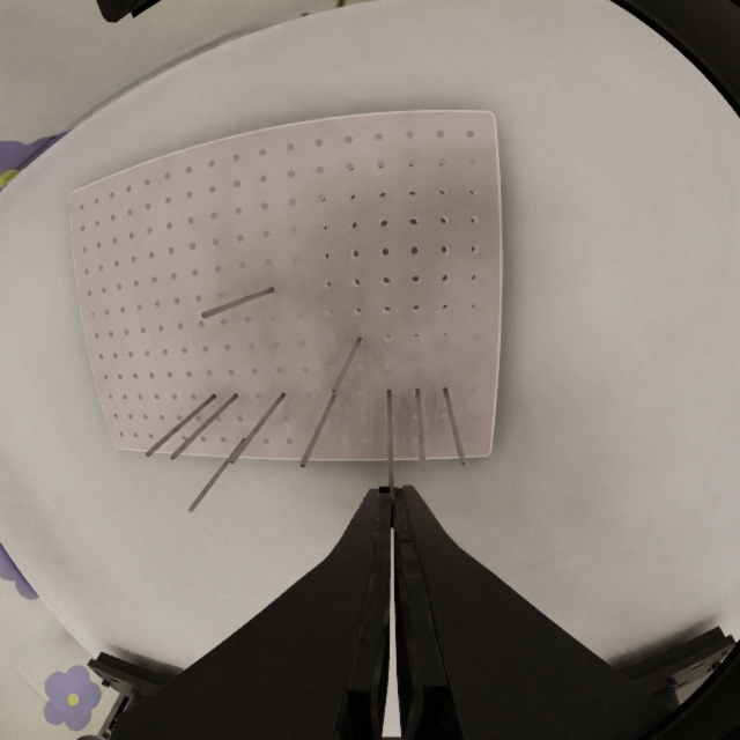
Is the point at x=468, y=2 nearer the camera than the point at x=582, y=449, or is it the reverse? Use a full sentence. Of the two, the point at x=468, y=2 and the point at x=582, y=449, the one nearest the camera is the point at x=468, y=2.
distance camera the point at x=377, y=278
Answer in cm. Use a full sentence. The image puts the point at x=377, y=278 at a depth of 12.0 centimeters.
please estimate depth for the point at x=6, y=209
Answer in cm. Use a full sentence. The point at x=6, y=209 sits 13.2 centimeters from the camera.
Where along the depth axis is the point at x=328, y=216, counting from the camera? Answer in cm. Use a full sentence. The point at x=328, y=216 has a depth from the camera of 11.5 centimeters.
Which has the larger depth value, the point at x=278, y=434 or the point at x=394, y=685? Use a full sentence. Measured from the camera, the farther of the point at x=278, y=434 and the point at x=394, y=685 is the point at x=394, y=685.
